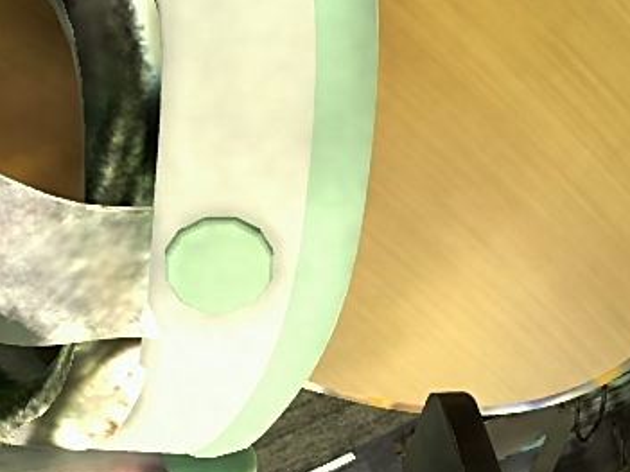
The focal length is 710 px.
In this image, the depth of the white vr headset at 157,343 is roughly 0.18 meters.
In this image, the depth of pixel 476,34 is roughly 0.25 meters.
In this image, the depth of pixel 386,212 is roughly 0.27 meters.
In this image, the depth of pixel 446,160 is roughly 0.26 meters.
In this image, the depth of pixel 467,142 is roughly 0.26 meters.
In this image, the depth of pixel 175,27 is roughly 0.14 meters.
